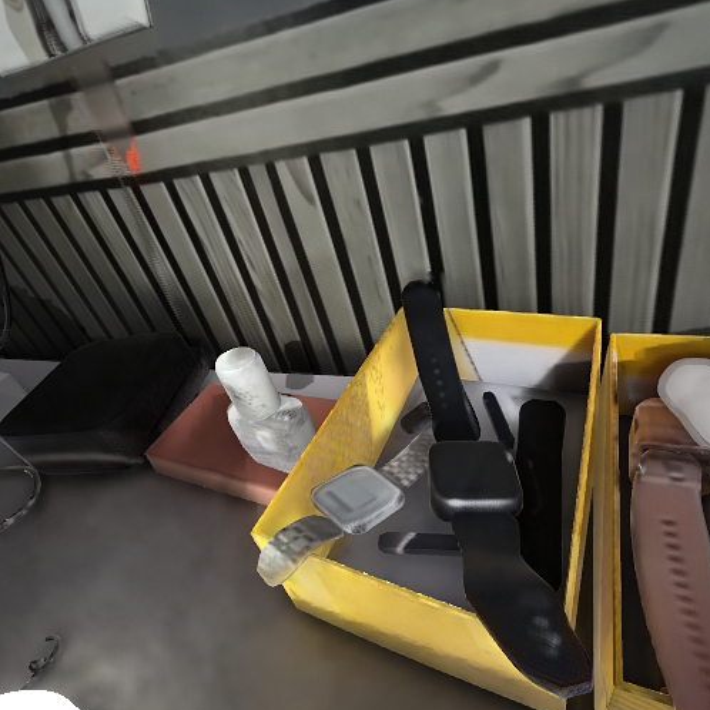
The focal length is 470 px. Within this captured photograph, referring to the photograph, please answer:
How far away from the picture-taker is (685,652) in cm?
11.2

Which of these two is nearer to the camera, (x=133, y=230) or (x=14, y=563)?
(x=14, y=563)

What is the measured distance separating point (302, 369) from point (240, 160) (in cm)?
14.8

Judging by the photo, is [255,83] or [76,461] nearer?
[255,83]

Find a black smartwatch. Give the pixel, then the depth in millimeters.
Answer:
(479, 525), 175 millimeters

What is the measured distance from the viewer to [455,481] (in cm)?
19.4

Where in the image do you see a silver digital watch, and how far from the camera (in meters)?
(338, 498), 0.180 meters

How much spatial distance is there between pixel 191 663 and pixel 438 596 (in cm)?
10.0

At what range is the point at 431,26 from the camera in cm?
18.5

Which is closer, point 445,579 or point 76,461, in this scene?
point 445,579

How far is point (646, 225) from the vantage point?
0.672 feet

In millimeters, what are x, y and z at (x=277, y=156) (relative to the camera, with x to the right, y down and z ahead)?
(-40, -103, 240)

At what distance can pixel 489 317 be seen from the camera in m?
0.239

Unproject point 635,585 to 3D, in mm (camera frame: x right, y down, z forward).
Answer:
(101, 83, 169)

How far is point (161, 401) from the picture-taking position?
0.289 m

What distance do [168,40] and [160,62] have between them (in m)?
0.012

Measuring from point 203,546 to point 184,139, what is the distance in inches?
8.31

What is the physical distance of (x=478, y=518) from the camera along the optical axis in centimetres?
17.9

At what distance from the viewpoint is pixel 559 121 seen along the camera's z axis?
0.191m

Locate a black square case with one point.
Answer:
(137, 391)
